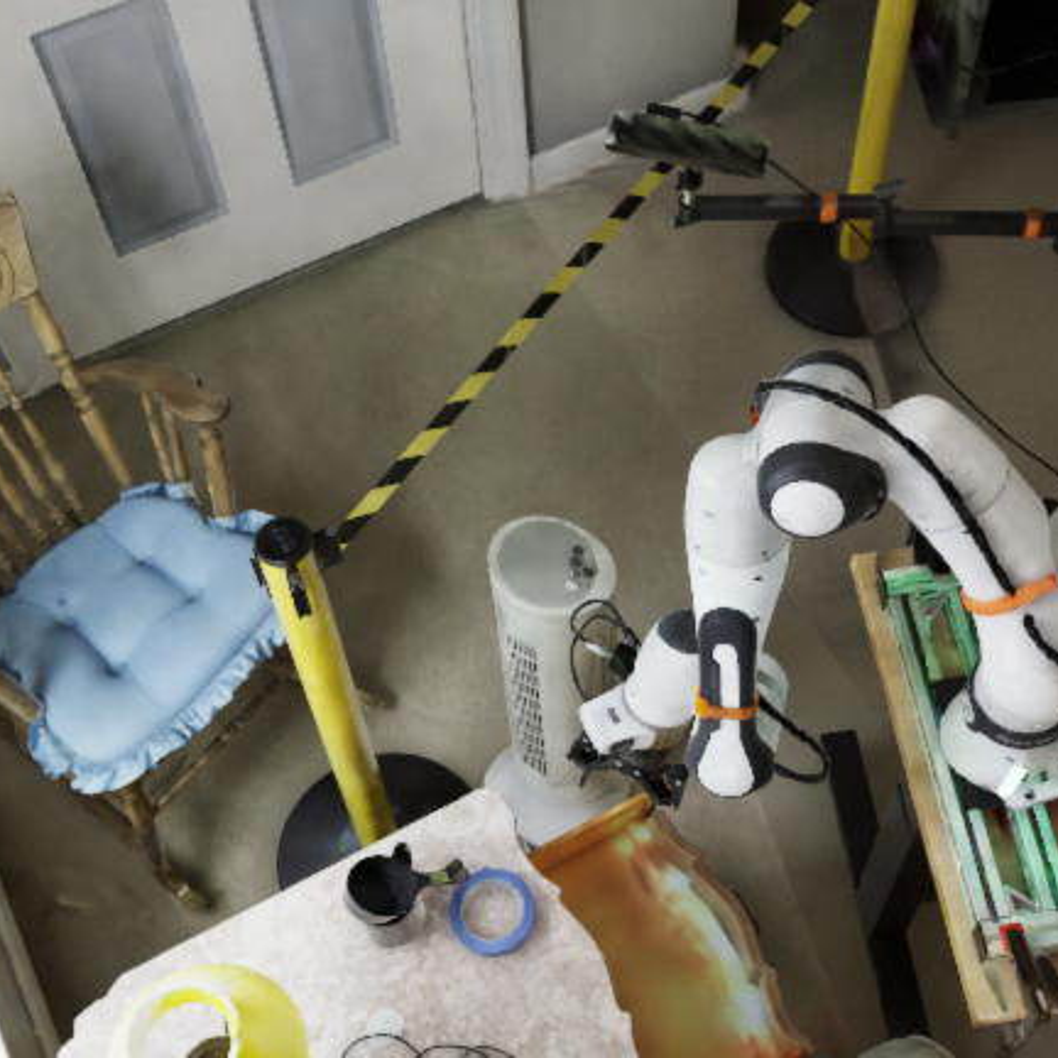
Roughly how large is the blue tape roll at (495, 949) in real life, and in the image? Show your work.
Actual size: about 11.1 cm
Edges: (493, 870), (493, 957)
Size in the image = 957 - 870 = 87 px
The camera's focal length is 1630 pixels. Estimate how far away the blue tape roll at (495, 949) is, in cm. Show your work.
Depth = focal length * actual size / size in the image = 1630 * 11.1 / 87 = 208.0 cm
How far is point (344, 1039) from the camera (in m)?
2.01
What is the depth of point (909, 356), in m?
3.21
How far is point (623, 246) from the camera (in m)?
3.36
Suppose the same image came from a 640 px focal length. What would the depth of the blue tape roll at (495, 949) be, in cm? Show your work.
Depth = focal length * actual size / size in the image = 640 * 11.1 / 87 = 81.7 cm
